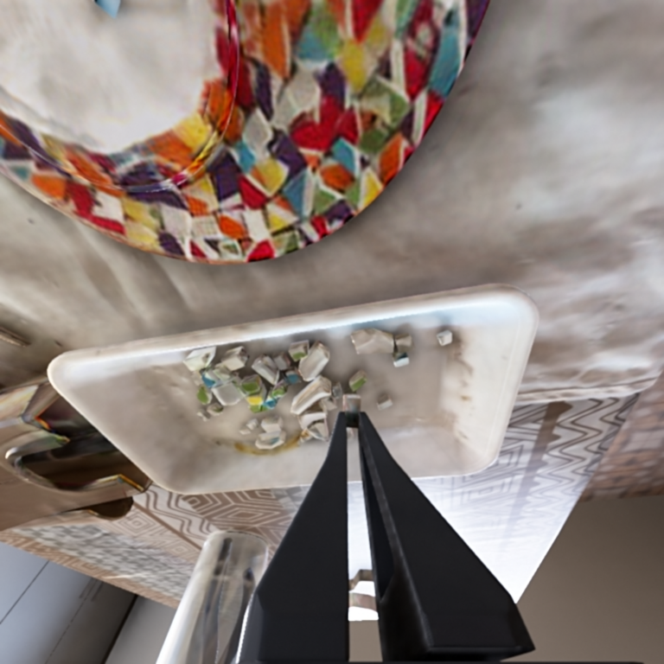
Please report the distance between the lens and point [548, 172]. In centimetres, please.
Roughly 10.4 cm from the viewpoint.
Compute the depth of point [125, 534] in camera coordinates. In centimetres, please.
I'd estimate 33.6 cm.
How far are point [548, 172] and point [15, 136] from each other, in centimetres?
Around 21.1 cm, point to point.
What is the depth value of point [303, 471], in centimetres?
Close to 19.1 cm.
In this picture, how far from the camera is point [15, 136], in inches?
Estimated at 3.2 in.
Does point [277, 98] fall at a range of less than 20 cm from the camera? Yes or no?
Yes
